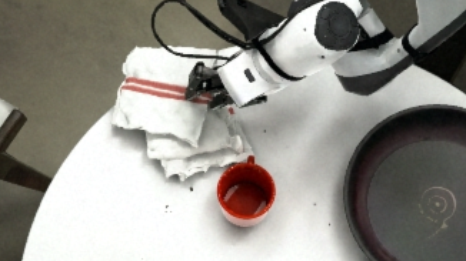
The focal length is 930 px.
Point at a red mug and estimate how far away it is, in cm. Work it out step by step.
Location: (249, 181)
Edge pixels: (226, 170), (265, 216)
Span in the image = √((265 - 226)² + (216 - 170)²) = 60 px
Real span ≈ 10.0 cm
Distance from the camera = focal length · real span / span in the image = 930 · 10.0 / 60 = 155.0 cm
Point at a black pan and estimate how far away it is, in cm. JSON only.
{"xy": [429, 186], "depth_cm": 152.1}
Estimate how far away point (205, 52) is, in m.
1.55
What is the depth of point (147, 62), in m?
1.56
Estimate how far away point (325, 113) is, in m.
1.57
